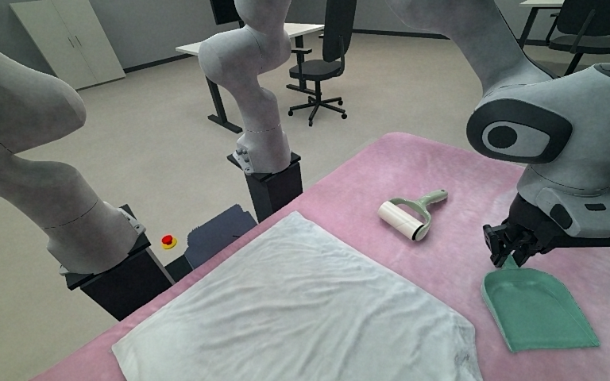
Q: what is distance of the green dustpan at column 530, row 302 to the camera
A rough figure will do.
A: 46 centimetres
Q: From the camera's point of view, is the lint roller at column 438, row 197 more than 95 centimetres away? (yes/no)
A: no
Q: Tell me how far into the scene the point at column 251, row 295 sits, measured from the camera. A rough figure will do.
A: 51 centimetres
